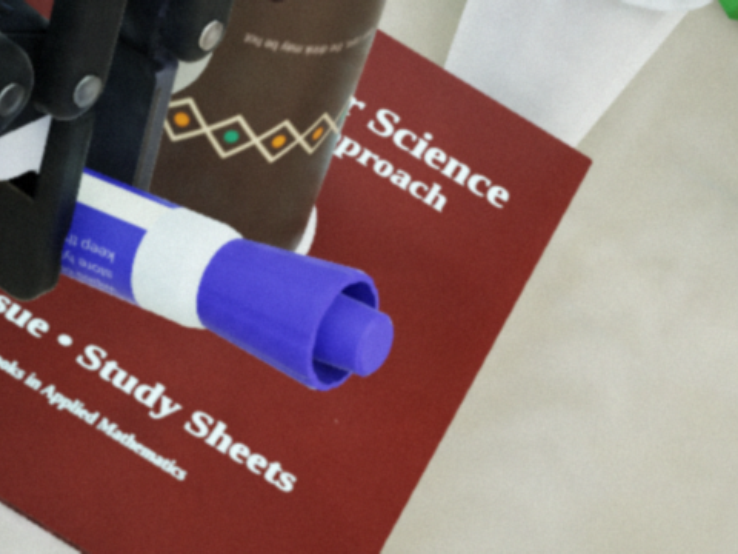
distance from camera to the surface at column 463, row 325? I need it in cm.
52.1
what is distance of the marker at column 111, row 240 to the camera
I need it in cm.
29.0
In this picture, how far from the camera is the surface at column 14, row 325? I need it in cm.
45.6
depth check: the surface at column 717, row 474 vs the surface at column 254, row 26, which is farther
surface at column 717, row 474
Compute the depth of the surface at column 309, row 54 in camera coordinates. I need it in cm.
44.6
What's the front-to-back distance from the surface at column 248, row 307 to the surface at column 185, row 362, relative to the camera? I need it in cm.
19.3
